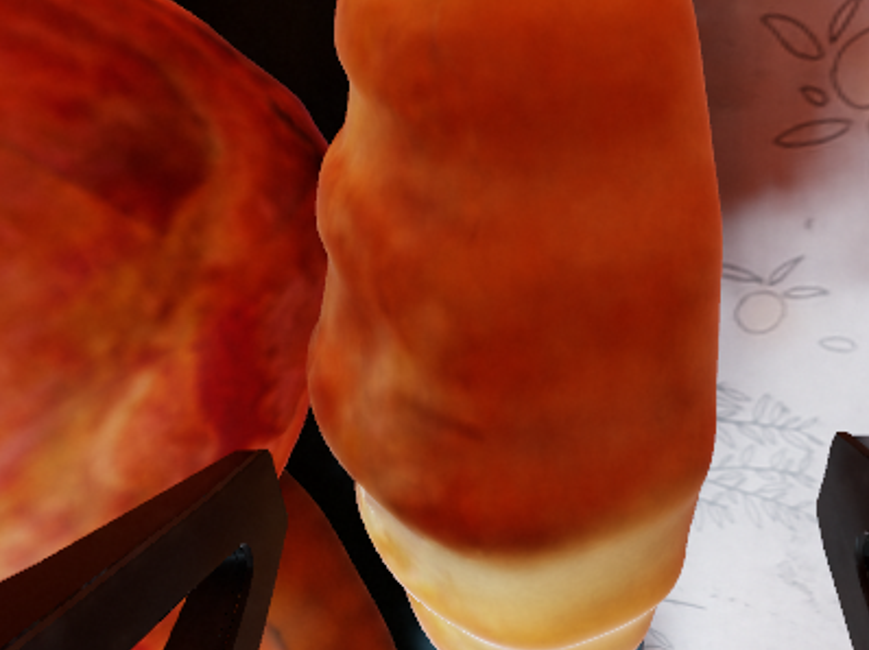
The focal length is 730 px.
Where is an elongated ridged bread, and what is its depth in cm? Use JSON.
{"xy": [448, 236], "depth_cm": 7.1}
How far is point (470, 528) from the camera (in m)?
0.077
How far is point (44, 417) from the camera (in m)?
0.093
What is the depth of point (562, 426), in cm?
7.3
